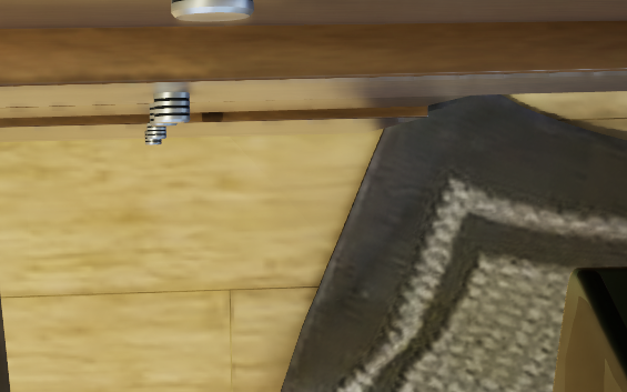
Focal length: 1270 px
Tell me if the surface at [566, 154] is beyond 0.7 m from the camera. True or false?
true
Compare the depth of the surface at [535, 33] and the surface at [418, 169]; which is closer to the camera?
the surface at [535, 33]
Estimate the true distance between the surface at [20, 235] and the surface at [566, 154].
0.466 m
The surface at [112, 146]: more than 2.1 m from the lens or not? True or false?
false
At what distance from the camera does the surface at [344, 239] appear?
1.089 m
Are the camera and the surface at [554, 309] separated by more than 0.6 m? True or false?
true
